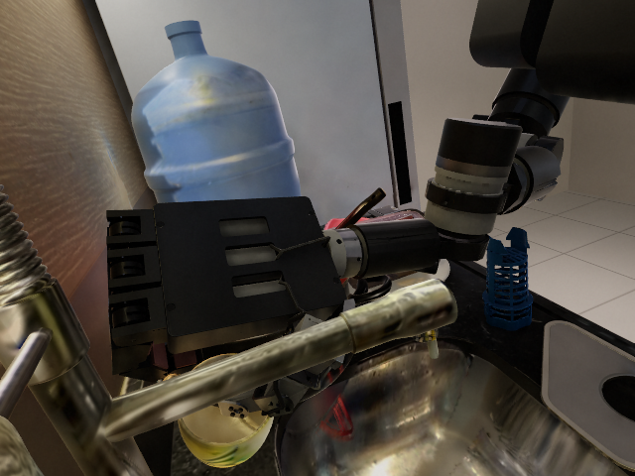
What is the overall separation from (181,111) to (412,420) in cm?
59.5

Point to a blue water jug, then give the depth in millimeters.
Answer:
(199, 98), 552 millimeters

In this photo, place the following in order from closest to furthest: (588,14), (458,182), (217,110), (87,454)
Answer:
(588,14)
(87,454)
(458,182)
(217,110)

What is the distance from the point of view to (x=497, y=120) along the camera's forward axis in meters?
0.61

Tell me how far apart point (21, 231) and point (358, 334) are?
0.15m

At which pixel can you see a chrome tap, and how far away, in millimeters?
[181,393], 171 millimeters

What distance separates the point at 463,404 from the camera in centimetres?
54.2

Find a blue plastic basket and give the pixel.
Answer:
(518,235)

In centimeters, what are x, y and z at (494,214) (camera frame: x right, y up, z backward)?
(17.1, 2.3, -34.9)

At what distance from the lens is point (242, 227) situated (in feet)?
0.97

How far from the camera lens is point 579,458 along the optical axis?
379 mm

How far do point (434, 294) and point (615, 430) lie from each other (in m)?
0.30

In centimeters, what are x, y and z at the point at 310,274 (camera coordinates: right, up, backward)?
(-0.6, -2.8, -28.3)

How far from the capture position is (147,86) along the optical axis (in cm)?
58.5

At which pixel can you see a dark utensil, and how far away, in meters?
[368,201], 0.539 meters

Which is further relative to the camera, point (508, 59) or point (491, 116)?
point (491, 116)

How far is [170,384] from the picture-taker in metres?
0.17

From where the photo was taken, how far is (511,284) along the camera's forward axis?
47.8 cm

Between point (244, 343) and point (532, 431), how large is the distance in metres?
0.36

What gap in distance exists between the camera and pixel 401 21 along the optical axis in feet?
3.17

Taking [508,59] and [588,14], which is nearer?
[588,14]
